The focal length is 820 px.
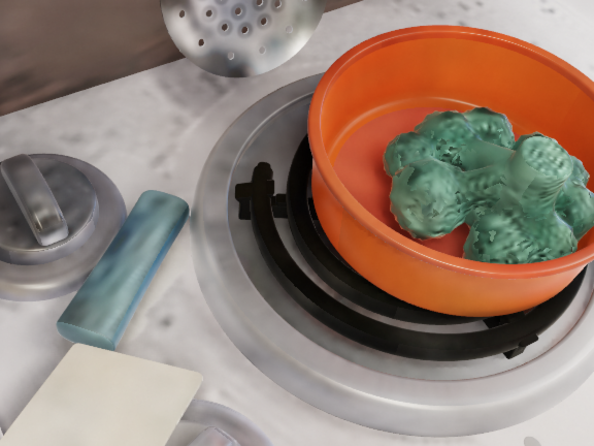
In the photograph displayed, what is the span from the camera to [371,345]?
0.723 ft

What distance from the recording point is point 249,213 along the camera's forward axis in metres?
0.249

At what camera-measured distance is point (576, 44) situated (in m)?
0.328

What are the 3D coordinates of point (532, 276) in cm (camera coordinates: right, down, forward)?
(5.6, 1.3, 19.8)

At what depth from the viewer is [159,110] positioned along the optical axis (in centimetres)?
28.3

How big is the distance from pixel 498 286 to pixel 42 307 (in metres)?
0.126

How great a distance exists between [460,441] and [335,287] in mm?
53

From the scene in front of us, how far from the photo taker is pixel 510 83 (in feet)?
0.846

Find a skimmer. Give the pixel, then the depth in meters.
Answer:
(218, 39), 0.209 meters

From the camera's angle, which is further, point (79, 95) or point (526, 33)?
point (526, 33)

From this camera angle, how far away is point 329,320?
22.1 cm

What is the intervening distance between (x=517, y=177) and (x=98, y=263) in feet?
0.381

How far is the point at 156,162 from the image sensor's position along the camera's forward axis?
0.882ft

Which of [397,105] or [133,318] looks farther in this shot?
[397,105]

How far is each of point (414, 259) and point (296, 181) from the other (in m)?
0.055

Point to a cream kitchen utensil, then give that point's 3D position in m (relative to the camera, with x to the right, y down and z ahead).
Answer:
(101,386), at (-0.050, 0.042, 0.207)

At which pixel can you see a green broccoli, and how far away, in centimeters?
(501,194), 21.7 centimeters

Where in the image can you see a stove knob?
(20, 200)

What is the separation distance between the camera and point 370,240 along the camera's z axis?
20.9 centimetres

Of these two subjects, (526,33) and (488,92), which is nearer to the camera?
(488,92)

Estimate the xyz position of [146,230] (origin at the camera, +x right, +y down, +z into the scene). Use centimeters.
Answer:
(-4.4, 0.2, 23.9)
